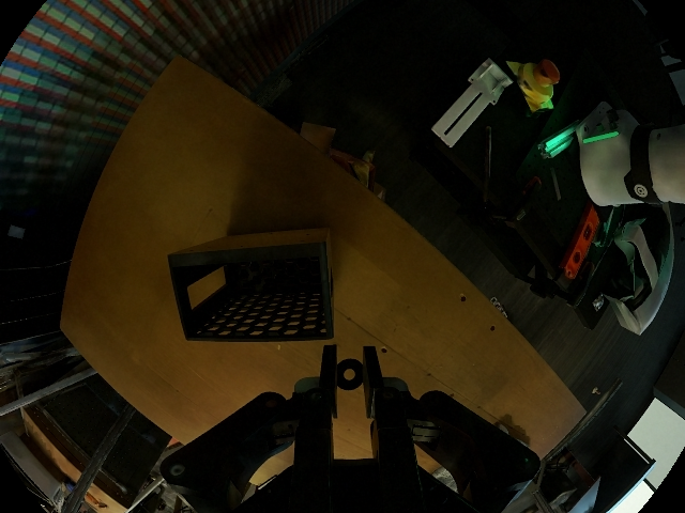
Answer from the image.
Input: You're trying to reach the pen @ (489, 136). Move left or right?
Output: right
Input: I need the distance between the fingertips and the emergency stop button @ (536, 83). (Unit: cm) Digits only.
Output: 44.4
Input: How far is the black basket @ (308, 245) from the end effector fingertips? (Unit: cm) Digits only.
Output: 8.5
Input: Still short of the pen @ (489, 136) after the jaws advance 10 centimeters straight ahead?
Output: Yes
